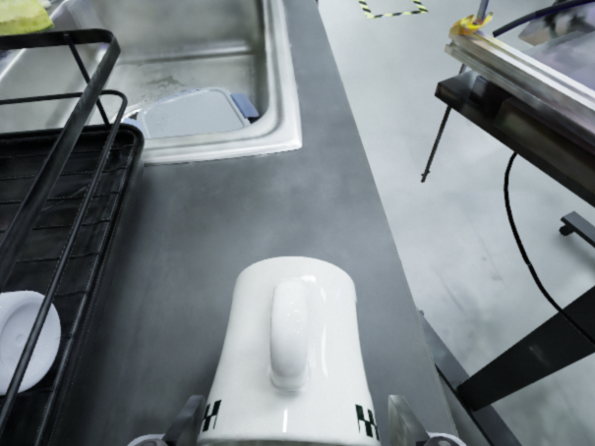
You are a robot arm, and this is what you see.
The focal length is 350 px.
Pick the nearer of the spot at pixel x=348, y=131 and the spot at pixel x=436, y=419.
spot at pixel x=436, y=419

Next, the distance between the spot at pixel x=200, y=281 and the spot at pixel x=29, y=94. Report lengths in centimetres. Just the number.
48.3

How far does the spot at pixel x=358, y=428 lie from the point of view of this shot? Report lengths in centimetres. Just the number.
13.9

